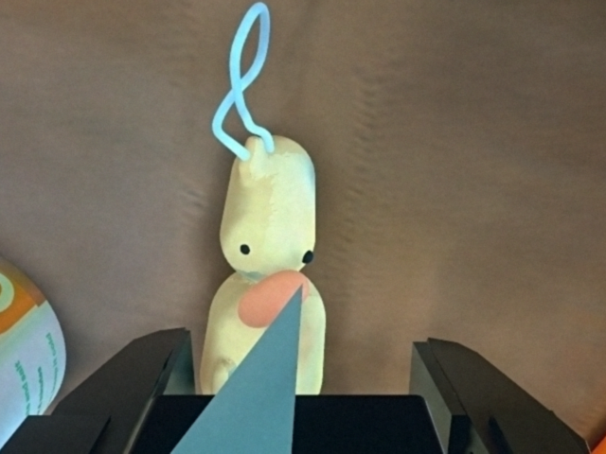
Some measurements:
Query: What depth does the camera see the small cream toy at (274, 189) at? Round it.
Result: 10 cm.
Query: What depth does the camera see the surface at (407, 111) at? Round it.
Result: 12 cm.
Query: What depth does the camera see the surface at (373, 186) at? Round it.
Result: 13 cm.
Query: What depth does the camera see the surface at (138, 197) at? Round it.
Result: 13 cm.
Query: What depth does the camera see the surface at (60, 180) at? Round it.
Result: 12 cm.
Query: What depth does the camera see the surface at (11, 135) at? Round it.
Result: 12 cm.
